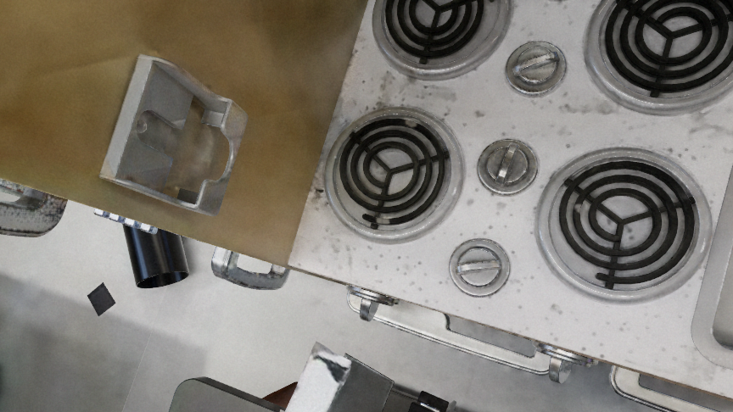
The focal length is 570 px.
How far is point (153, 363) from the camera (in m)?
1.219
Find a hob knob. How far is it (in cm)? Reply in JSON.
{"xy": [502, 170], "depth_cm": 49.7}
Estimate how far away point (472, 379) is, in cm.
102.9
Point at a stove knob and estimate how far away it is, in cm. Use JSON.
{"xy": [470, 266], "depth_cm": 49.3}
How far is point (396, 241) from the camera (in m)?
0.526
